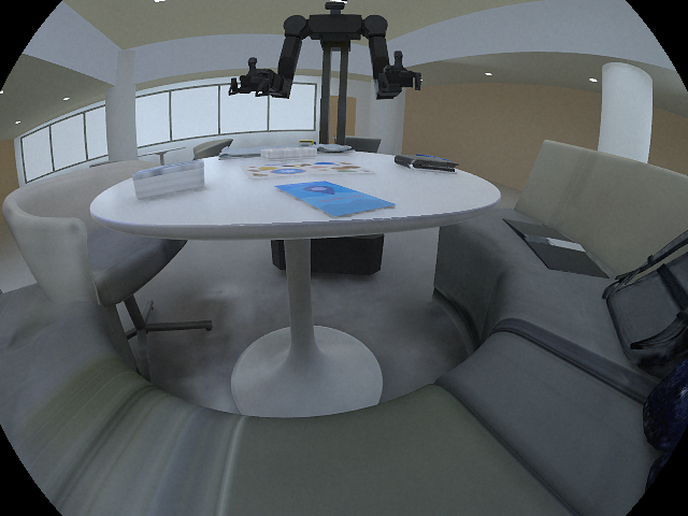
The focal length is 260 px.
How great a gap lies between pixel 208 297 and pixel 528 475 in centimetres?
136.9

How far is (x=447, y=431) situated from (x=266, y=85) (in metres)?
1.035

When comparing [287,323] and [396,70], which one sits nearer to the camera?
[396,70]

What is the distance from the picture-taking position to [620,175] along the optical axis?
61.3 centimetres

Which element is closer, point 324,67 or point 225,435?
point 225,435

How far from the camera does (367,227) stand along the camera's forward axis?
0.185 meters

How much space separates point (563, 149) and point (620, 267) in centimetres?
69.7

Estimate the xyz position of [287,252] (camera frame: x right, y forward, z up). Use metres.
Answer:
(-0.129, 0.593, 0.014)

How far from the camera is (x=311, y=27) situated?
938 mm

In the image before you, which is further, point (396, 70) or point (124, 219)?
point (396, 70)

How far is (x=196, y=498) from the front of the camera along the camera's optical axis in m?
0.150

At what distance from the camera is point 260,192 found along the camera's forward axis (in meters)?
0.250

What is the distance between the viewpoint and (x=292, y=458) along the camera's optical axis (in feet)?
0.700

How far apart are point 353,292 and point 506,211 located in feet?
3.030

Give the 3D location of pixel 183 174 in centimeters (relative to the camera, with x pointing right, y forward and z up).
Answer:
(-18.5, 25.4, 9.6)

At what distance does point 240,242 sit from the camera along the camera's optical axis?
1.814 m

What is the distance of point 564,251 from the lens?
0.724 metres
